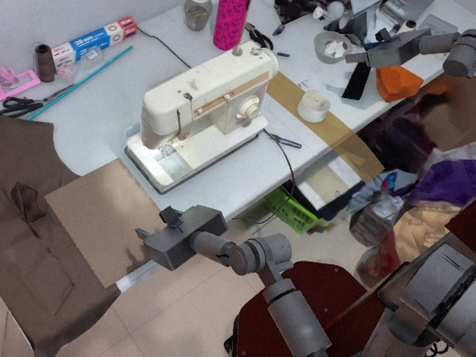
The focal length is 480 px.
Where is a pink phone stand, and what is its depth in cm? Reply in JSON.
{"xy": [4, 96], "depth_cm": 140.3}
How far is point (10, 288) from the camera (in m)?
1.108
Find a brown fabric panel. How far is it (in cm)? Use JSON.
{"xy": [46, 272], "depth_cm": 113.6}
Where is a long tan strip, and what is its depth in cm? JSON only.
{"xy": [344, 139], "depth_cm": 144.0}
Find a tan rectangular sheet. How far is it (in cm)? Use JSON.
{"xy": [114, 248], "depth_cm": 118.3}
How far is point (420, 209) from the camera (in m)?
1.631
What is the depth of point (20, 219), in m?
1.203
